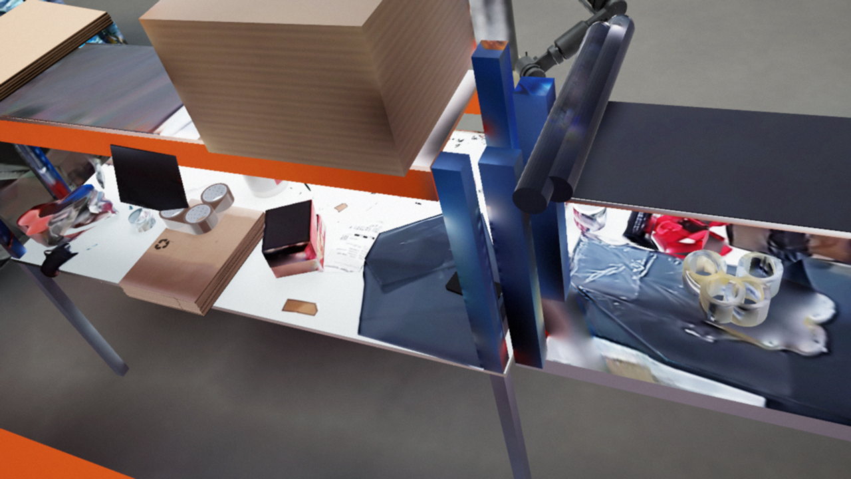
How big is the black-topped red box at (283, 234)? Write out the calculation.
Physical size ≈ 17.1 cm
Endpoints: (262, 239), (317, 228)
Apparent size = √((317 − 262)² + (239 − 228)²) = 56 px
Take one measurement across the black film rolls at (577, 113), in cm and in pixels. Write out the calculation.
Physical size ≈ 9.8 cm
Endpoints: (553, 103), (599, 124)
Apparent size = √((599 − 553)² + (124 − 103)²) = 51 px
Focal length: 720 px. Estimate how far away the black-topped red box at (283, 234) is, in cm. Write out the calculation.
Depth = focal length × physical size ÷ apparent size = 720 × 17.1 ÷ 56 = 219.9 cm
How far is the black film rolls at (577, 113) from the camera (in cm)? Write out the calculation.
Depth = focal length × physical size ÷ apparent size = 720 × 9.8 ÷ 51 = 138.4 cm
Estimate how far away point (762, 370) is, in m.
1.67
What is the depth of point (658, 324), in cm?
180.8
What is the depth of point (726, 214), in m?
1.21
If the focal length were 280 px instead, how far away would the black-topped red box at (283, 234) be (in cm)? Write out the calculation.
Depth = focal length × physical size ÷ apparent size = 280 × 17.1 ÷ 56 = 85.5 cm
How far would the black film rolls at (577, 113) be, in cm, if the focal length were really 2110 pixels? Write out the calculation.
Depth = focal length × physical size ÷ apparent size = 2110 × 9.8 ÷ 51 = 405.5 cm
